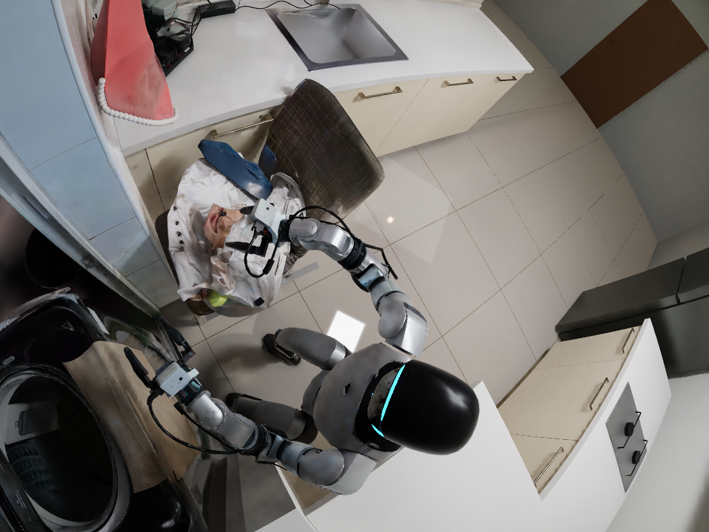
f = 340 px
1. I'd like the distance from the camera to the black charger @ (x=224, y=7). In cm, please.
about 96.3 centimeters
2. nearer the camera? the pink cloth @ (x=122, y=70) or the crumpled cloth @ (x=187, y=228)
the pink cloth
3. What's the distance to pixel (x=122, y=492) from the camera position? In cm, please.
about 54.2 centimeters
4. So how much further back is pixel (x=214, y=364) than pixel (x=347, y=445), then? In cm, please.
about 91.8 centimeters
